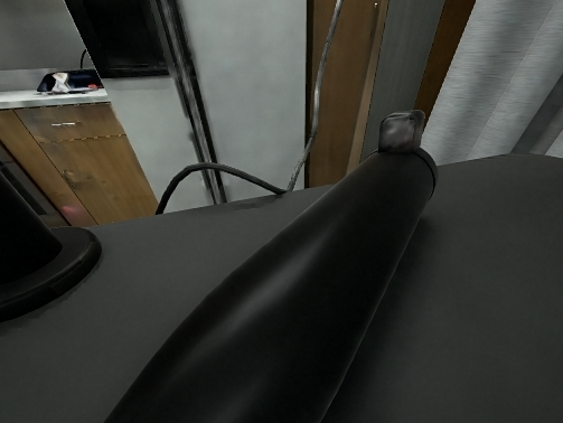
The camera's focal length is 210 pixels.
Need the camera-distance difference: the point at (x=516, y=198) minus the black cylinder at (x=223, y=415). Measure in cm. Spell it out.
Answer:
Ten centimetres.
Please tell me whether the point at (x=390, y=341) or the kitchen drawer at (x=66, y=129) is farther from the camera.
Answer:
The kitchen drawer at (x=66, y=129).
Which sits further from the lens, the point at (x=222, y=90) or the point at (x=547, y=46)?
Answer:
The point at (x=222, y=90).
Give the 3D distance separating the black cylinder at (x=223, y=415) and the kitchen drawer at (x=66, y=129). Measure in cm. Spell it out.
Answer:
One hundred forty-nine centimetres.
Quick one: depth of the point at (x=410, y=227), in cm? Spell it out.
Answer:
Eight centimetres.
